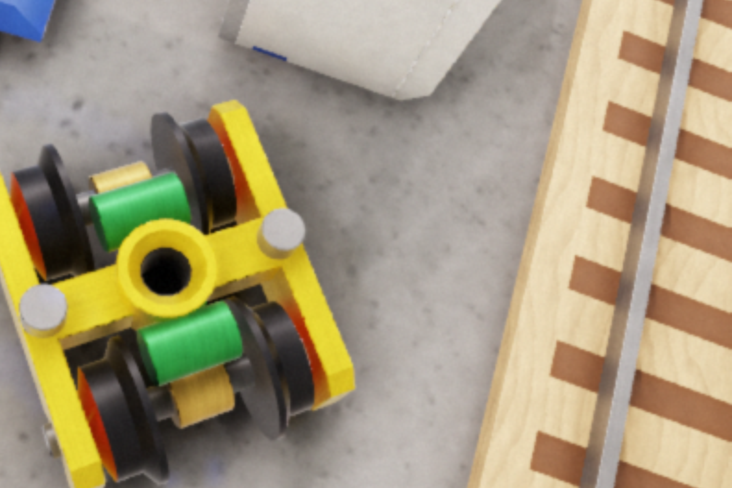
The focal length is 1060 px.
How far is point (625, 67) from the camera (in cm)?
27.2
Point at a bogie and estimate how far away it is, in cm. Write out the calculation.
Pixel: (128, 206)
Edge pixels: (22, 342), (302, 245)
Size in pixels = sqrt((302 - 22)**2 + (342 - 245)**2) = 296 px
Actual size ~ 5.8 cm
Distance from the camera = focal length * actual size / size in pixels = 1060 * 5.8 / 296 = 20.8 cm
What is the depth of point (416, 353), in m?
0.245
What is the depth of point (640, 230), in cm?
25.1
